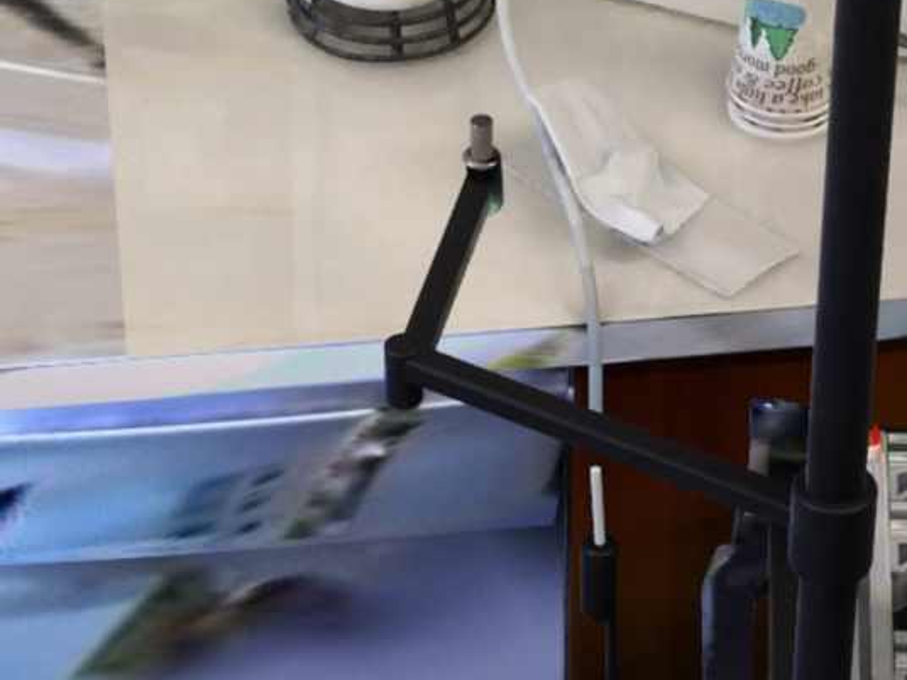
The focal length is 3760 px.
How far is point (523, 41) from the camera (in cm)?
298.2
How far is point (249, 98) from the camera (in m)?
2.917
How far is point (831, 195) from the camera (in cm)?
204.4
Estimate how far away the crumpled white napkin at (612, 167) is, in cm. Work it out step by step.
True span ≈ 14.9 cm
Endpoints: (531, 89), (676, 229)
Apparent span = √((676 - 531)² + (229 - 89)²) = 202 px
Depth = focal length · true span / apparent span = 3760 · 14.9 / 202 = 277.3 cm
